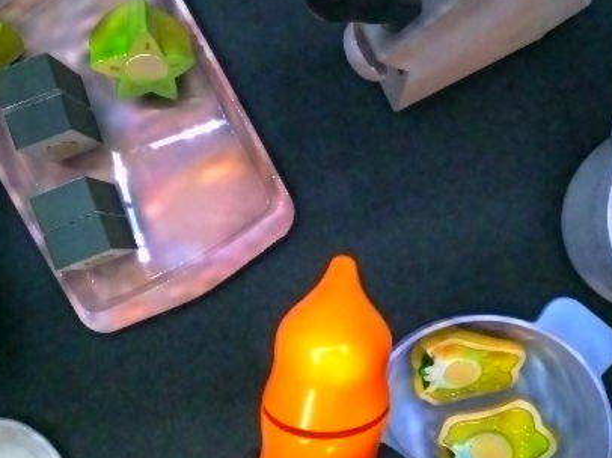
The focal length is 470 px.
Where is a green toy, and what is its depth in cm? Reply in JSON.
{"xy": [145, 54], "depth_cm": 24.3}
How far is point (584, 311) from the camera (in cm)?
22.1
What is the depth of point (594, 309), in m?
0.271
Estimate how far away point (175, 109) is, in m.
0.285
